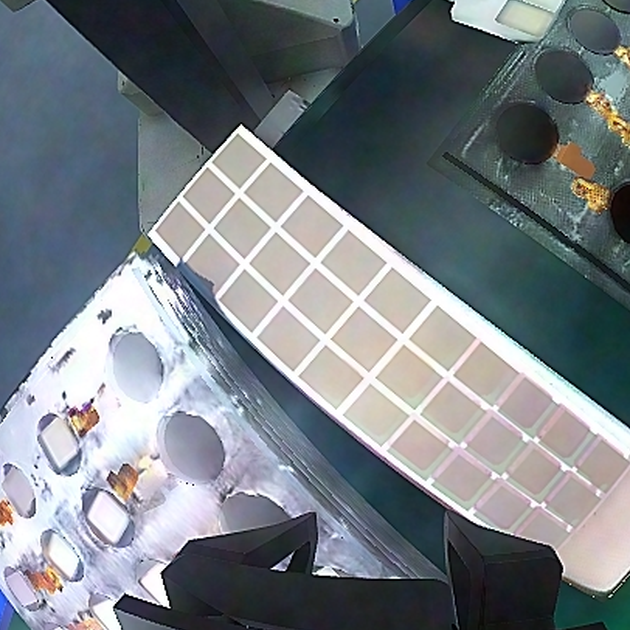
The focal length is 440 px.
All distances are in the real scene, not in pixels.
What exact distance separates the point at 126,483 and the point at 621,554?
1.013 feet

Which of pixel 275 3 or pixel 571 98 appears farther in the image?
pixel 275 3

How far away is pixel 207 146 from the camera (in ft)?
2.330

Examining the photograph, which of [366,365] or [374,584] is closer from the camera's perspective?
[374,584]

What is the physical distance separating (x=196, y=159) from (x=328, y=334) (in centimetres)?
68.5

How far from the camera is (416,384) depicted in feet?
0.778

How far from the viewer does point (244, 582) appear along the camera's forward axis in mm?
95

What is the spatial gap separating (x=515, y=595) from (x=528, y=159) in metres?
0.231

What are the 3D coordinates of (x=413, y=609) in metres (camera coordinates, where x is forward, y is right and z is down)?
(0.081, 0.017, 0.066)

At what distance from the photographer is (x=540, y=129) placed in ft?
0.743

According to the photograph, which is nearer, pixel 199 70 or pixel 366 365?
pixel 366 365

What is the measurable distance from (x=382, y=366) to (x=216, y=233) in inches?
4.95

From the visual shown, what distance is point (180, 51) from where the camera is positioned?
0.440 meters

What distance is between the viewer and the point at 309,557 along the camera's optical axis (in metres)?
0.158

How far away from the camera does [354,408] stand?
0.244 m

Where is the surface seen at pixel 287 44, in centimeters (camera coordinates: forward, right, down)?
(66.2, -6.6, -46.0)

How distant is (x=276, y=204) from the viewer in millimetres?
254
